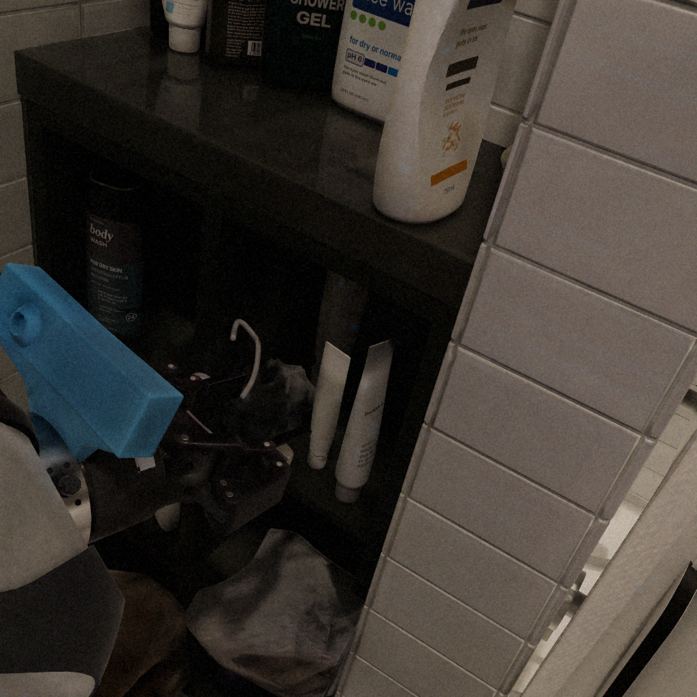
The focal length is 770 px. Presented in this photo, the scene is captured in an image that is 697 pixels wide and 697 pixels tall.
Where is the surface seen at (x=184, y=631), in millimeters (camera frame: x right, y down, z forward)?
(-195, 337, 916)

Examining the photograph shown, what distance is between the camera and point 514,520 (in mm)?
540

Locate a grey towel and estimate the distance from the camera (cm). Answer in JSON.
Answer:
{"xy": [298, 631], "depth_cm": 71.5}

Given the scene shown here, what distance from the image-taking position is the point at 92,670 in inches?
10.28

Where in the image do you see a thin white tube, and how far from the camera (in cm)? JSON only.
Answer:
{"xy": [357, 476], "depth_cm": 67.0}

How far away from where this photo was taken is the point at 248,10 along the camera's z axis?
680mm

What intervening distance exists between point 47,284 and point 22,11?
1.158 ft

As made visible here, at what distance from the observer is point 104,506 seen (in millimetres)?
411

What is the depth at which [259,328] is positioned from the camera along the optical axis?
75.2cm

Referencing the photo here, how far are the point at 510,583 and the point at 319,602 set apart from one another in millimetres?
225

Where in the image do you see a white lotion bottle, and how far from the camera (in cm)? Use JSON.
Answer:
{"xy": [413, 179], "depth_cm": 49.6}

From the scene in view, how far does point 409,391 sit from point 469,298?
14.62 inches

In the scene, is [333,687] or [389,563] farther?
[333,687]

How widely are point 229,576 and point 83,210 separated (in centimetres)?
44.1

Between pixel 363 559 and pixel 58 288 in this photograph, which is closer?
pixel 58 288

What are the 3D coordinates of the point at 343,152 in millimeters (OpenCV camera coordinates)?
(-4, -154, 604)

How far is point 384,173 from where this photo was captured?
1.643 feet

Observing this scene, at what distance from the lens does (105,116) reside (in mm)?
626

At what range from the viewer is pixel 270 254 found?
703mm

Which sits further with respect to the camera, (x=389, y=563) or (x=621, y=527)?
(x=621, y=527)
